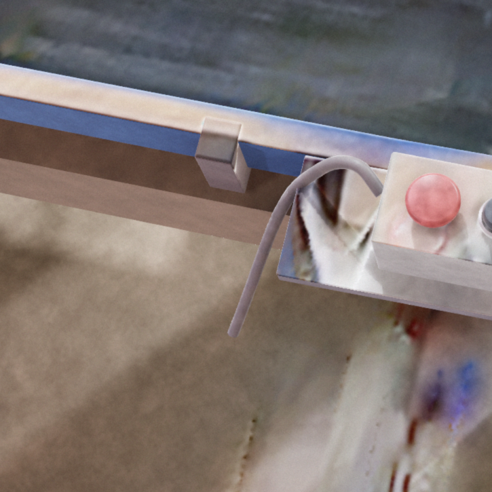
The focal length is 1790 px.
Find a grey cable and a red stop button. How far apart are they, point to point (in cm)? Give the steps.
Grey cable: at (352, 162), depth ≈ 131.0 cm
Red stop button: at (431, 192), depth ≈ 125.1 cm
Difference across the image ≈ 5.9 cm
Depth difference = 131.0 - 125.1 = 5.9 cm
Straight-line distance = sqrt(difference across the image^2 + depth difference^2) = sqrt(5.9^2 + 5.9^2) = 8.3 cm
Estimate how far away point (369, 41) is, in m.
1.449
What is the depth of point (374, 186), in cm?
130.6
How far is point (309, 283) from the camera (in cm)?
134.4
